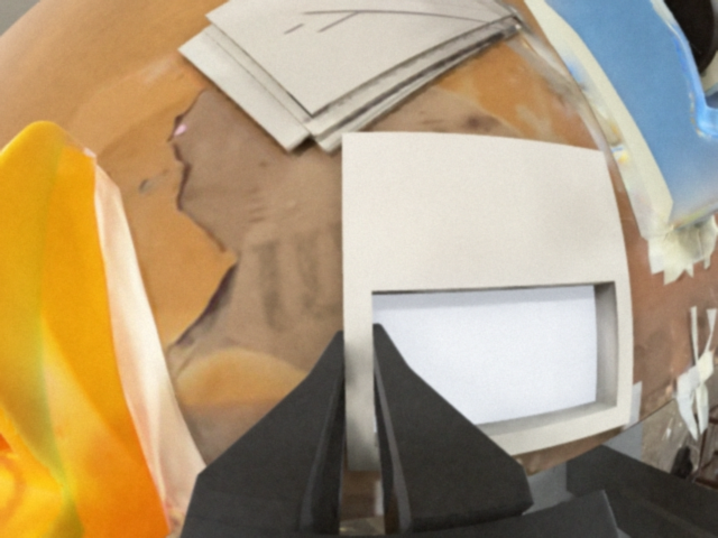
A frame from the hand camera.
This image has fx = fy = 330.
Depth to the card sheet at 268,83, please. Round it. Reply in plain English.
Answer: Around 0.13 m.
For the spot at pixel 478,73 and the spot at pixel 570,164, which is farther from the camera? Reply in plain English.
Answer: My answer is the spot at pixel 478,73.
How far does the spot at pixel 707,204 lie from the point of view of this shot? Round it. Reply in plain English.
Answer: It's about 0.09 m away.
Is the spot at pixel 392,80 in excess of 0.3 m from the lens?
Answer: nope
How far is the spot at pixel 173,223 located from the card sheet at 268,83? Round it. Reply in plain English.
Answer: I get 0.08 m.
